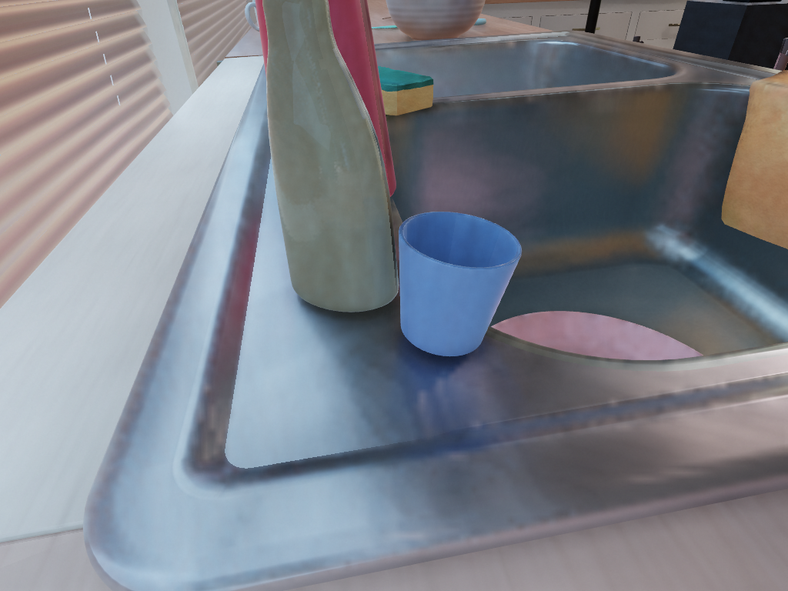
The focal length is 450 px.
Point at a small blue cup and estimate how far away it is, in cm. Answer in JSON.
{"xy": [441, 253], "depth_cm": 16.2}
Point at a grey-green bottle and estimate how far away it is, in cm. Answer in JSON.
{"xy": [338, 270], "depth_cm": 15.9}
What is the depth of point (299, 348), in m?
0.158
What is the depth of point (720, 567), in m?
0.097
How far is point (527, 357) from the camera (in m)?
0.151
